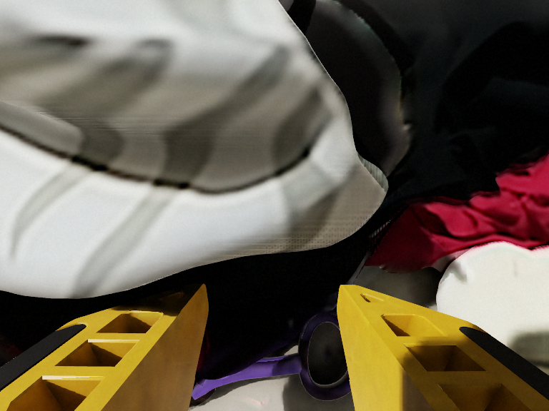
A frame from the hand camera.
Q1. Which one is more in the foreground, pixel (342, 305) or the purple handled scissors at (314, 391)?
A1. Pixel (342, 305)

Q2. How far does the camera sit from pixel (171, 358)? Answer in centimeters. Roughly is fine.
A2. About 6 cm

Q3. What's the z-distance of pixel (492, 40) from the camera? Answer in centimeters. Roughly is fine.
A3. About 13 cm

Q4. How far away does pixel (210, 219) sit from the point where this was shot? Answer in centimeters. Roughly is fine.
A4. About 5 cm

Q5. Which is the more distant of pixel (77, 290) and pixel (484, 144)?
A5. Pixel (484, 144)

Q6. How far off is pixel (409, 315) from whoever took this picture? Answer in centimeters. Roughly is fine.
A6. About 7 cm

Q7. How long would a straight line from pixel (77, 290) to the purple handled scissors at (314, 391) be? Answer in centimeters. Roughly is fine.
A7. About 12 cm

